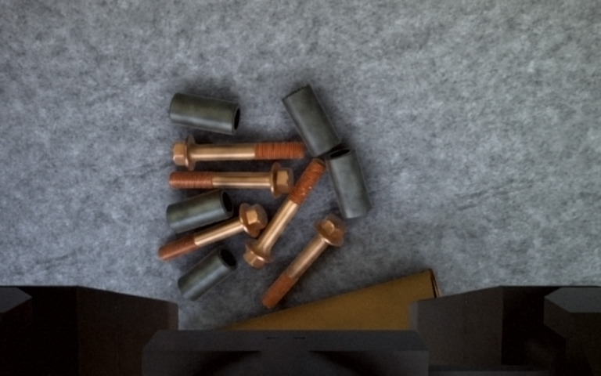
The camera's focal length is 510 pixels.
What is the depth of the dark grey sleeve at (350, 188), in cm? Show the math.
Actual span ≈ 3.9 cm
Endpoints: (338, 150), (359, 216)
Apparent span = √((359 − 338)² + (216 − 150)²) = 69 px
Distance = focal length × actual span / apparent span = 510 × 3.9 / 69 = 28.8 cm
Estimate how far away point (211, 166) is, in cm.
30.6
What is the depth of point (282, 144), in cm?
28.8
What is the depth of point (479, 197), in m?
0.291
